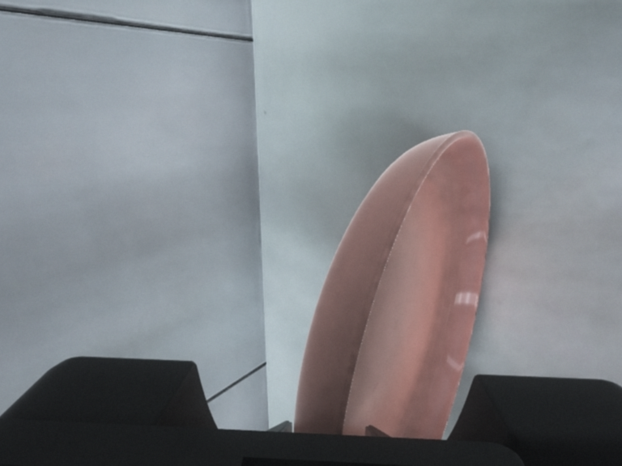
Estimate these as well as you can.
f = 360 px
Of the pink plate seen at (438,209) and the spot at (315,349), the one in front from the camera's view is the spot at (315,349).
Between the spot at (219,405) and the spot at (72,160), the one more in the foreground is the spot at (72,160).
Of the spot at (423,404) and the spot at (348,49), the more distant from the viewpoint is the spot at (348,49).
Looking through the camera, the spot at (101,61) is about 274mm away.
The camera is separated from the spot at (615,69) by 178mm.
In the real scene, the spot at (423,404) and the pink plate seen at (438,209) are separated by 133mm, point to point.
